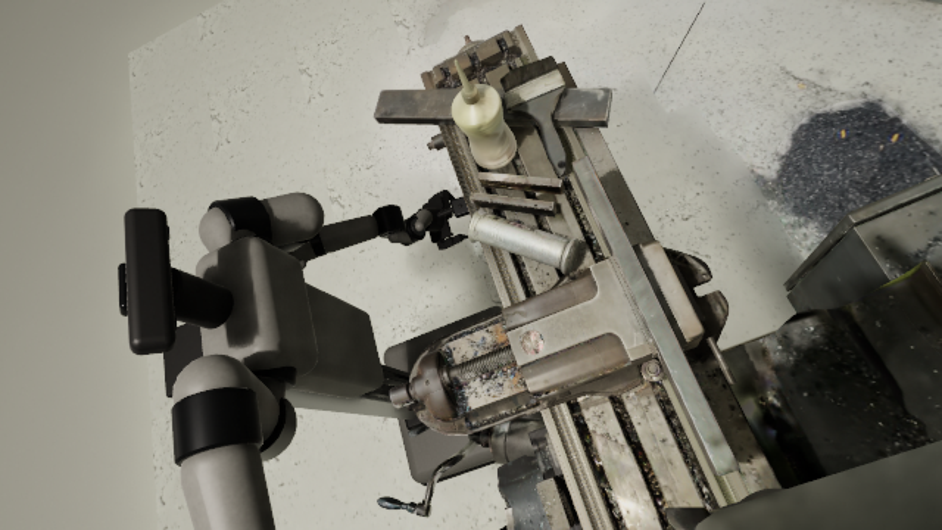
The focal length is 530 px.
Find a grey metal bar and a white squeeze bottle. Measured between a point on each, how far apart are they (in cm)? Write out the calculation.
Grey metal bar: pixel (593, 195), depth: about 75.7 cm
White squeeze bottle: pixel (477, 117), depth: about 82.5 cm
Gap in the image plane: about 21.1 cm
Depth gap = 82.5 - 75.7 = 6.8 cm
Distance = sqrt(gap in the image plane^2 + depth gap^2) = sqrt(21.1^2 + 6.8^2) = 22.2 cm
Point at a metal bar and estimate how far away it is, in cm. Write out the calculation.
Position in the image: (511, 206)
Edges: (469, 198), (556, 209)
Span in the image = sqrt((556 - 469)^2 + (209 - 198)^2) = 88 px
Real span: about 15.2 cm
Depth = focal length * real span / span in the image = 530 * 15.2 / 88 = 91.5 cm
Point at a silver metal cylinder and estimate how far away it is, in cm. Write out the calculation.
Position in the image: (495, 230)
Edges: (469, 224), (576, 258)
Span in the image = sqrt((576 - 469)^2 + (258 - 224)^2) = 112 px
Real span: about 18.3 cm
Depth = focal length * real span / span in the image = 530 * 18.3 / 112 = 86.6 cm
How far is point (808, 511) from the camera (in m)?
0.189
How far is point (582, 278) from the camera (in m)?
0.775
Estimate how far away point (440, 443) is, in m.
1.706
